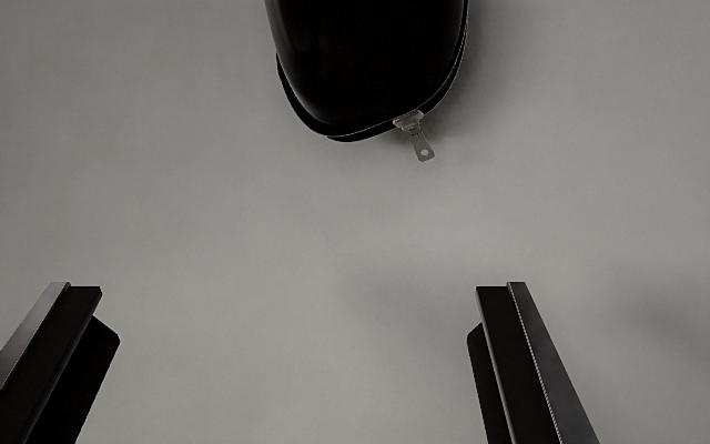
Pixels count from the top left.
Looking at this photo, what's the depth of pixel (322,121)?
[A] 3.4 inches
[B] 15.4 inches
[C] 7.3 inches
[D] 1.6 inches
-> [C] 7.3 inches
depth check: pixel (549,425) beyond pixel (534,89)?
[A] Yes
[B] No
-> [B] No
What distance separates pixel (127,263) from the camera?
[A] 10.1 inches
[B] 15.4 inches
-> [A] 10.1 inches
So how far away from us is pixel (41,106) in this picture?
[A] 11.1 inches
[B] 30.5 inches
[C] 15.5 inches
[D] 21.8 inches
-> [A] 11.1 inches
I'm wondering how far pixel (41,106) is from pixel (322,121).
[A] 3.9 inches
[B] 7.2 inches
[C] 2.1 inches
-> [B] 7.2 inches
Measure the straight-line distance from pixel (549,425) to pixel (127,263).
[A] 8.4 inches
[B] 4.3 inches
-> [A] 8.4 inches
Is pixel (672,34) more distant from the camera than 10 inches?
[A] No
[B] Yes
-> [A] No
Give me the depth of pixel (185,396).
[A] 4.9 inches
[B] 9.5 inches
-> [B] 9.5 inches
